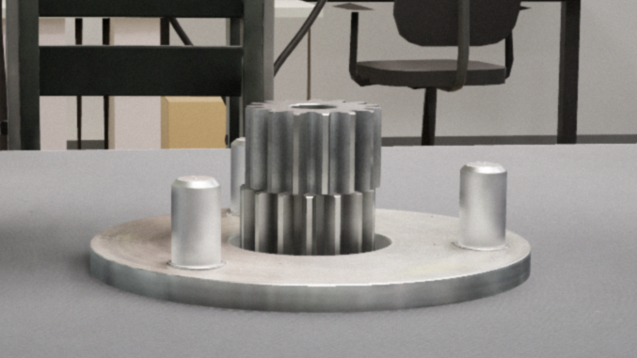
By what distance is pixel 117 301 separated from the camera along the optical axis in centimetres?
51.8

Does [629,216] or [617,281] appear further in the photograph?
[629,216]

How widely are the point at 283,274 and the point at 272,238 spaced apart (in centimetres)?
4.2

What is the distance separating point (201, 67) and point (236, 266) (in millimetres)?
617

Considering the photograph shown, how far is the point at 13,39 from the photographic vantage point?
3.645ft

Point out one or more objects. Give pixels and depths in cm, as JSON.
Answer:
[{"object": "steel planetary gear", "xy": [328, 136], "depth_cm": 54.6}, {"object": "silver carrier plate", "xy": [451, 272], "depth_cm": 52.4}]

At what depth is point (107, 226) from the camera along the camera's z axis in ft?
2.099

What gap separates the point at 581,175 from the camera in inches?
30.65

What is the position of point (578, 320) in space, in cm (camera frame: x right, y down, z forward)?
(7.1, 3.9, 49.9)

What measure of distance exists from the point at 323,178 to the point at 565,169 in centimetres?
27.0

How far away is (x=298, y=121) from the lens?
54.5 centimetres

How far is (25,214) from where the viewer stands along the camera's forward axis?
0.664 m

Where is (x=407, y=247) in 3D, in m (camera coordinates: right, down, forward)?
(0.027, 0.021, 0.561)

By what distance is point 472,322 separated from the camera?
49.5 centimetres

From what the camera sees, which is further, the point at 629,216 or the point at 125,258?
the point at 629,216

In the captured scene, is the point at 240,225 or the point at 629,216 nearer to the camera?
the point at 240,225

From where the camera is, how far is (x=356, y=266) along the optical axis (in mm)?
531

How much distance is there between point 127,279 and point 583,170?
0.316 metres
